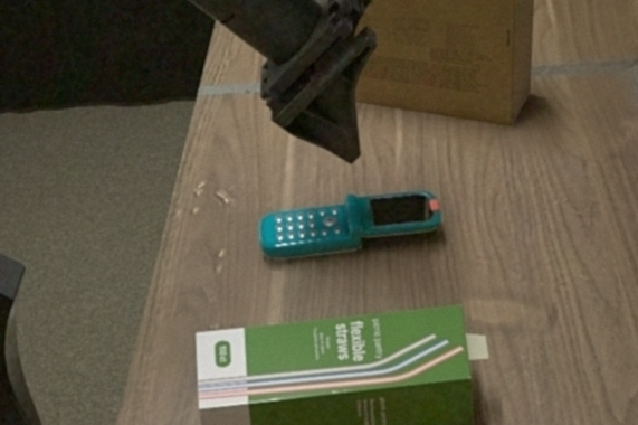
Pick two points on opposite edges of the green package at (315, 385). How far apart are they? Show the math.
True size ≈ 18.3 cm
Edge pixels: (198, 398), (470, 369)
Size in pixels = √((470 − 198)² + (398 − 369)²) = 274 px
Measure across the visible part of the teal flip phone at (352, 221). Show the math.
True size ≈ 15.6 cm
Edge pixels: (260, 244), (437, 201)
Size in pixels = √((437 − 260)² + (244 − 201)²) = 182 px
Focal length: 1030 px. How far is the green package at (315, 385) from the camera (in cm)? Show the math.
Depth = focal length × true size ÷ size in pixels = 1030 × 18.3 ÷ 274 = 68.8 cm
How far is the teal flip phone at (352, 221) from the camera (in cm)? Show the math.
Depth = focal length × true size ÷ size in pixels = 1030 × 15.6 ÷ 182 = 88.3 cm
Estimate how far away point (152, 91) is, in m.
2.719
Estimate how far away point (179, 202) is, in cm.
96.5
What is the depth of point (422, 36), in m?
0.976
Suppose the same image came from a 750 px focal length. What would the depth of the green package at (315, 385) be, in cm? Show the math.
Depth = focal length × true size ÷ size in pixels = 750 × 18.3 ÷ 274 = 50.1 cm
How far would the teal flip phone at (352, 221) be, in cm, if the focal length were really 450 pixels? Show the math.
Depth = focal length × true size ÷ size in pixels = 450 × 15.6 ÷ 182 = 38.6 cm
